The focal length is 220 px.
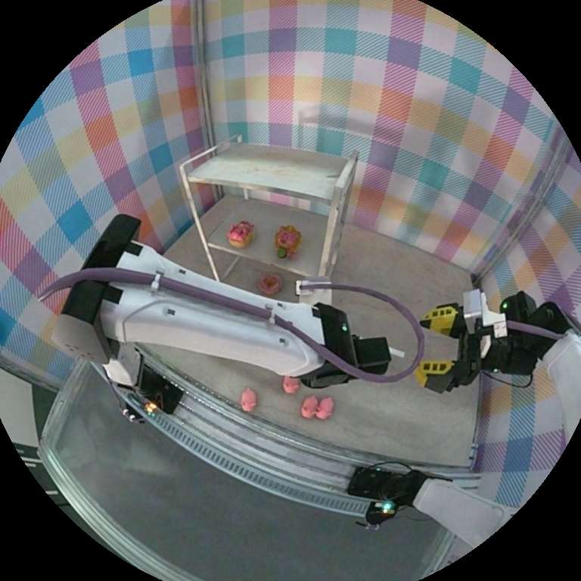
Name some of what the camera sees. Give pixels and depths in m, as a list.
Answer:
- pink donut shaped toy (266, 285): 0.593 m

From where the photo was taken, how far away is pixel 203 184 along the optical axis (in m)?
0.803

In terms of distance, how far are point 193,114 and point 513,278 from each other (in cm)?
127.0

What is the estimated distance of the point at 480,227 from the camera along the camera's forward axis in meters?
0.547

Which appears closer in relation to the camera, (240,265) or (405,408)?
(405,408)

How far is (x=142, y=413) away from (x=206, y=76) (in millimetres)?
1061

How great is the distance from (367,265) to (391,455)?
54.4cm

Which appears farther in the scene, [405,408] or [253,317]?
[405,408]

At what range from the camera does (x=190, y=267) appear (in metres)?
0.644

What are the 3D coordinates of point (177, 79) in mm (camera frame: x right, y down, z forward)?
(-370, -689, 404)

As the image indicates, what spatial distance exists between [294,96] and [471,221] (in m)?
0.720

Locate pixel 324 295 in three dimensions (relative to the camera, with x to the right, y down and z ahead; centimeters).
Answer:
(5.4, 0.8, 34.8)

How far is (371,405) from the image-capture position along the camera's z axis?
0.426m

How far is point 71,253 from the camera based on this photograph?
1.212 feet

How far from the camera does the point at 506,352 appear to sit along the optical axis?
182mm

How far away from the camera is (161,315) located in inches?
4.72

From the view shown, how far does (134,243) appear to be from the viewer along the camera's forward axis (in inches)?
4.93

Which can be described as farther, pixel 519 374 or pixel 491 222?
pixel 491 222
